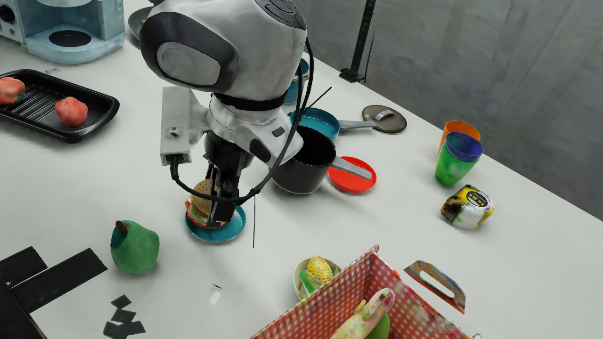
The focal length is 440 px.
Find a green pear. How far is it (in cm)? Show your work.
Position in the image: (132, 249)
Edges: (110, 241), (158, 253)
Span in pixels = √((158 − 110)² + (253 − 241)²) = 49 px
Real span ≈ 6.8 cm
Distance = focal length × real span ÷ span in pixels = 440 × 6.8 ÷ 49 = 61.1 cm
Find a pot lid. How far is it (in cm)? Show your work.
Position in the image: (395, 120)
Edges: (361, 111), (406, 126)
Span in pixels = √((406 − 361)² + (126 − 111)²) = 47 px
Real span ≈ 11.3 cm
Distance = focal length × real span ÷ span in pixels = 440 × 11.3 ÷ 47 = 105.8 cm
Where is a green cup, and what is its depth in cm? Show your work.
Position in the image: (451, 173)
Edges: (437, 159), (466, 174)
Span in pixels = √((466 − 437)² + (174 − 159)²) = 33 px
Real span ≈ 6.4 cm
Distance = focal length × real span ÷ span in pixels = 440 × 6.4 ÷ 33 = 85.3 cm
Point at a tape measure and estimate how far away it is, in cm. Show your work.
Position in the image: (457, 209)
Edges: (453, 195), (484, 222)
Span in pixels = √((484 − 453)² + (222 − 195)²) = 41 px
Real span ≈ 7.6 cm
Distance = focal length × real span ÷ span in pixels = 440 × 7.6 ÷ 41 = 81.6 cm
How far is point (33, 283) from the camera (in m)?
0.587
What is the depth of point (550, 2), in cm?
108.5
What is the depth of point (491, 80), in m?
1.253
